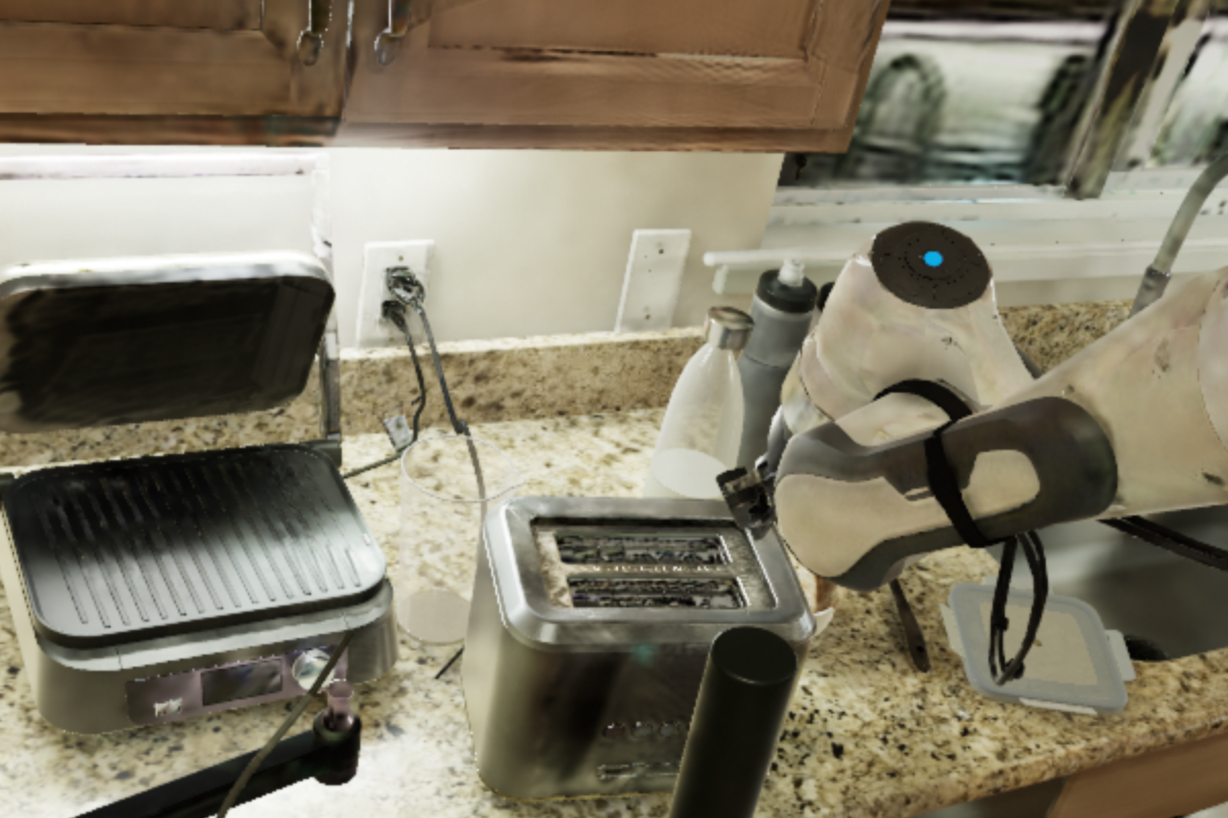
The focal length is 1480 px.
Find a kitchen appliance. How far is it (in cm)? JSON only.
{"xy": [207, 569], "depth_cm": 124.8}
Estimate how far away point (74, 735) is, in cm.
119.2
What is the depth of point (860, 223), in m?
1.838
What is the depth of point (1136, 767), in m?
1.581
